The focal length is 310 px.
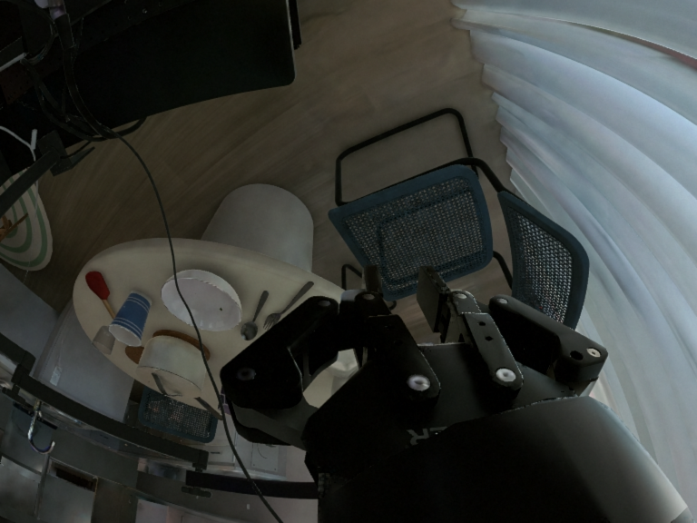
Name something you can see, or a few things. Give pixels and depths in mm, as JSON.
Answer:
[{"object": "white saucepan", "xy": [161, 355], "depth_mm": 672}, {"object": "chair", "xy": [510, 205], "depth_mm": 602}]

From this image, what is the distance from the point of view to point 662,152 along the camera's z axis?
0.882ft

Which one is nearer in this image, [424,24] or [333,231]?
[424,24]

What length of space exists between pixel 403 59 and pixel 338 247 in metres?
0.954

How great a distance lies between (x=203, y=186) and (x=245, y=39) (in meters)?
1.127

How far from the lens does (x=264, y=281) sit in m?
0.594

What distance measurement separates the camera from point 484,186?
1.328m

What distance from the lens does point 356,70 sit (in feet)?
3.176

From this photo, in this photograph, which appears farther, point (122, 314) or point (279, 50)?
point (122, 314)

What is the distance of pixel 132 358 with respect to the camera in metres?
0.871

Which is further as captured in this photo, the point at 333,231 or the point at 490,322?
the point at 333,231

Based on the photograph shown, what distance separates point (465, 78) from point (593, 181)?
26.74 inches

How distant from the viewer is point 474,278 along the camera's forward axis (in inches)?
70.34

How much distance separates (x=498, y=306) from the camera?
11.9 centimetres

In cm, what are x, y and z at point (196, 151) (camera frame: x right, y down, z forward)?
(-65.4, -47.5, 115.7)

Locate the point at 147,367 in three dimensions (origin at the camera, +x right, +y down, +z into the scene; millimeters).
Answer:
(-514, 270, 639)

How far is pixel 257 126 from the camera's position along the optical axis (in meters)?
1.108

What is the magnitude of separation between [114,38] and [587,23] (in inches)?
28.87
